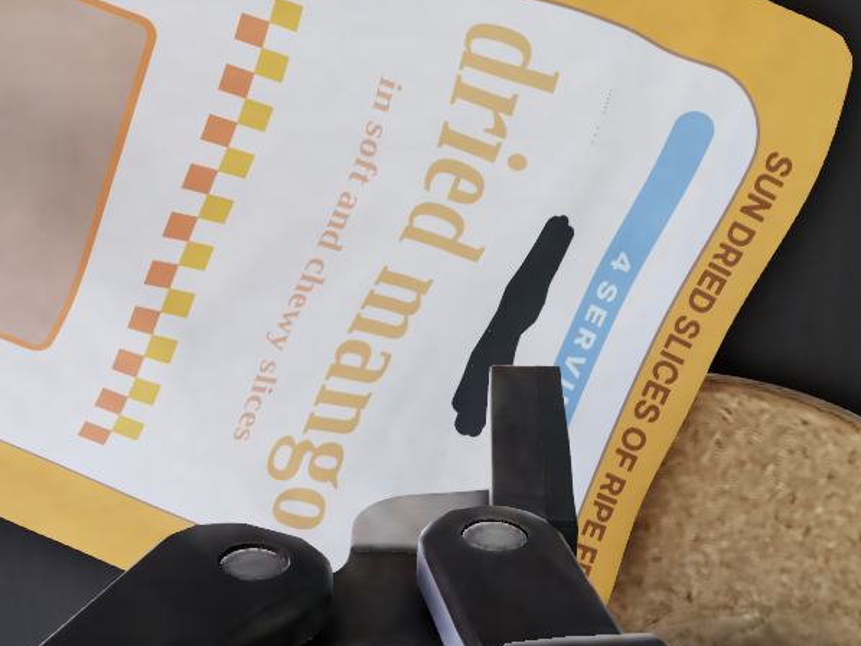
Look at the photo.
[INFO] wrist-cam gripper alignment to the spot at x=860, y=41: right 4.5 centimetres and up 1.8 centimetres
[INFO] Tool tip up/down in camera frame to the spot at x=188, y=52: up
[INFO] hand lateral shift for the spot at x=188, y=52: left 7.1 centimetres
